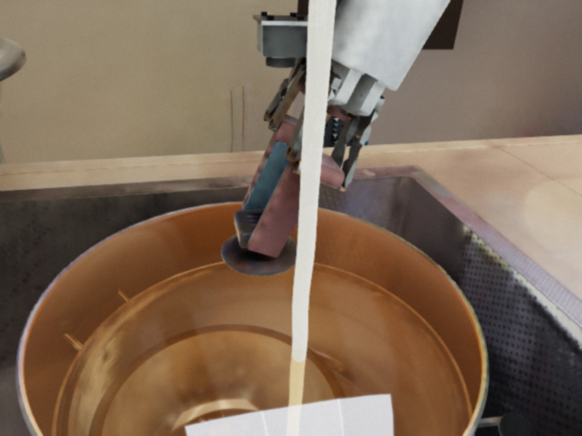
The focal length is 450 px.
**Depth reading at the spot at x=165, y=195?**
459 millimetres

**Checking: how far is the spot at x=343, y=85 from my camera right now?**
226 millimetres

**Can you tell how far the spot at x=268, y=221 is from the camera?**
271 millimetres

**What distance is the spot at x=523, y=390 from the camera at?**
360 millimetres

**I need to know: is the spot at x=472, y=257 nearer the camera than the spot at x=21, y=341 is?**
no

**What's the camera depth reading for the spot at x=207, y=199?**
472 millimetres

